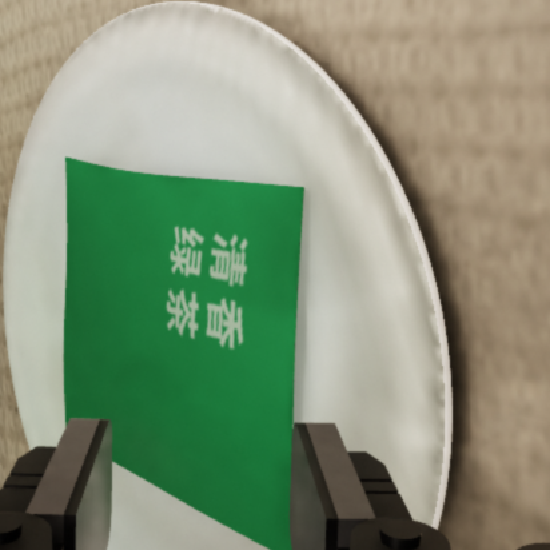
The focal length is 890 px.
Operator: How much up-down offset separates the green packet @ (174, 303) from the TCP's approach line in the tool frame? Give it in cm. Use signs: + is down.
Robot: -1.3
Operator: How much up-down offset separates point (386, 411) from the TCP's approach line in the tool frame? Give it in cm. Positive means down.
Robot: -0.3
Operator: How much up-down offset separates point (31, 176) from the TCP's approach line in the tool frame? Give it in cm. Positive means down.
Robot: -3.9
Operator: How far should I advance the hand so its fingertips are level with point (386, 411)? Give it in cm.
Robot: 2.8
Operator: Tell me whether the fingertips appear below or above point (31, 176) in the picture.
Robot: below
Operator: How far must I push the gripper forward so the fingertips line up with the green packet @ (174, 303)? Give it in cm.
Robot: 7.4
